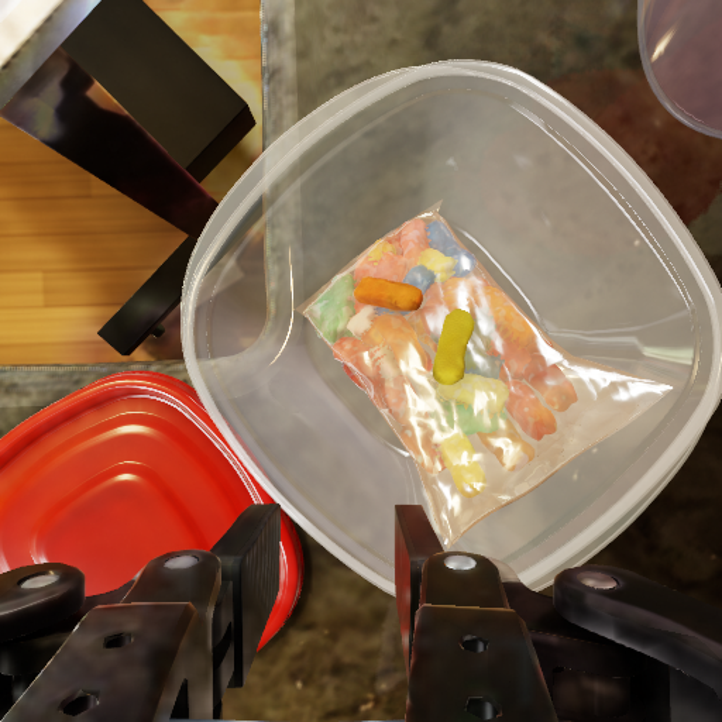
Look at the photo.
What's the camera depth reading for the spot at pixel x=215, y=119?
96.6 centimetres

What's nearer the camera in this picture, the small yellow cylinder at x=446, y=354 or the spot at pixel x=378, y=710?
the small yellow cylinder at x=446, y=354

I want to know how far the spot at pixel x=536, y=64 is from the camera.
24.7 centimetres

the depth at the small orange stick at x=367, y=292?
21.1 centimetres

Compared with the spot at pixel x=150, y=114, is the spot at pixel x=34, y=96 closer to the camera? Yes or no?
yes

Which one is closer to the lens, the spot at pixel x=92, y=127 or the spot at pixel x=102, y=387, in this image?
the spot at pixel x=102, y=387

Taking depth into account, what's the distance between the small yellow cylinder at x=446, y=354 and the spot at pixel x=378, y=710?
19.0 centimetres

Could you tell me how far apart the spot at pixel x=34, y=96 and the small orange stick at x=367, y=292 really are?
39.5 centimetres

